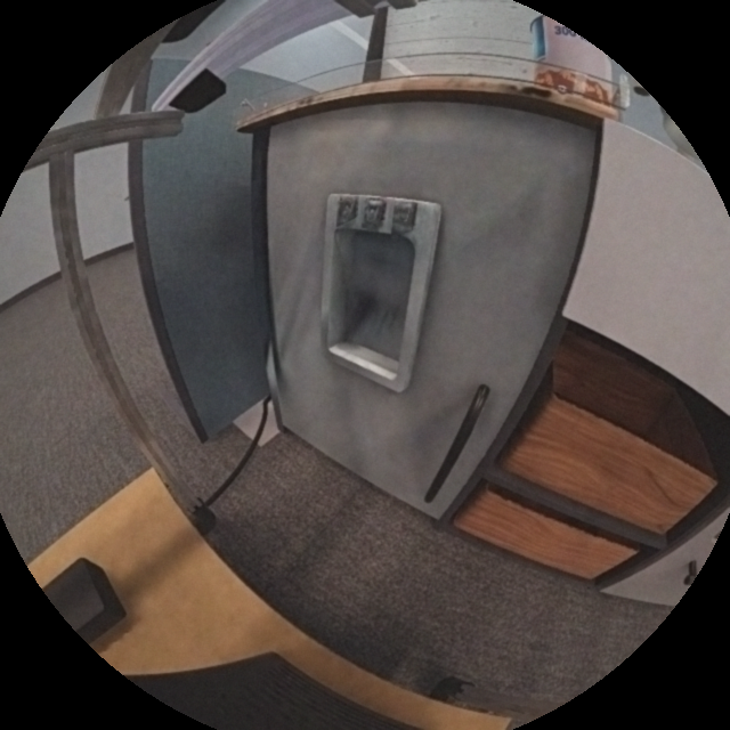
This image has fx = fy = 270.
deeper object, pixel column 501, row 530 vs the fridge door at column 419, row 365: Pixel column 501, row 530.
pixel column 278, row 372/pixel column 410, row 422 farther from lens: Pixel column 278, row 372.
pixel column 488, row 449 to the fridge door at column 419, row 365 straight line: 114 mm.
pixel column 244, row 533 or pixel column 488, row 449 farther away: Pixel column 244, row 533.
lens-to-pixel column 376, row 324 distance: 283 mm.
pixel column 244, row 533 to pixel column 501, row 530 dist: 381 mm.
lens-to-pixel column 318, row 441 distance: 439 mm.
